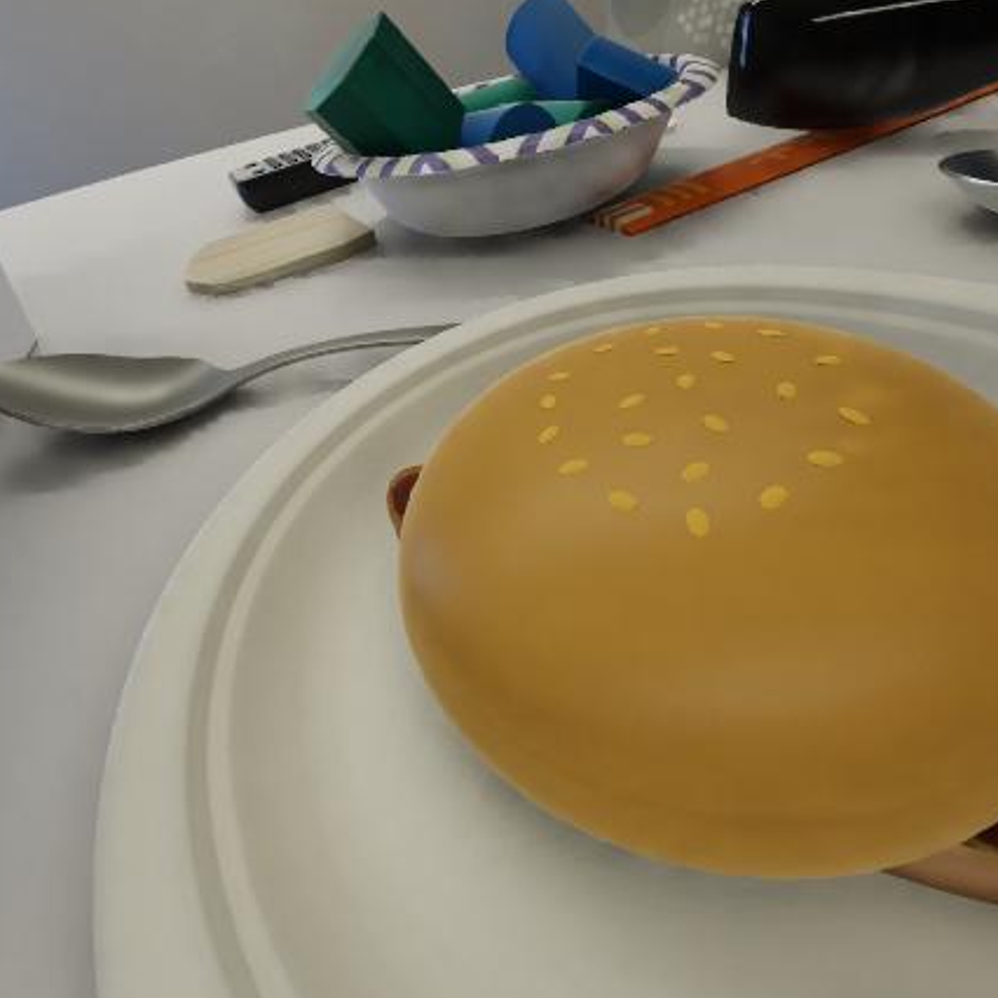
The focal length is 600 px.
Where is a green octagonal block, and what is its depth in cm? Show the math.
Position in the image: (373, 115)
Opposite edges: (342, 149), (428, 63)
Apparent size = √((428 - 342)² + (149 - 63)²) = 122 px
Actual size ≈ 3.9 cm
Distance from the camera = focal length · actual size / apparent size = 600 · 3.9 / 122 = 19.2 cm
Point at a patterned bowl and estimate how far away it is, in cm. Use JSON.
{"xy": [415, 200], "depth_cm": 20.4}
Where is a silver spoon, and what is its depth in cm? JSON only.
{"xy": [76, 383], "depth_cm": 16.6}
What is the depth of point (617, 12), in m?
0.41
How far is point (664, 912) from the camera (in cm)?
5.6
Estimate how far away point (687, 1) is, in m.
0.37
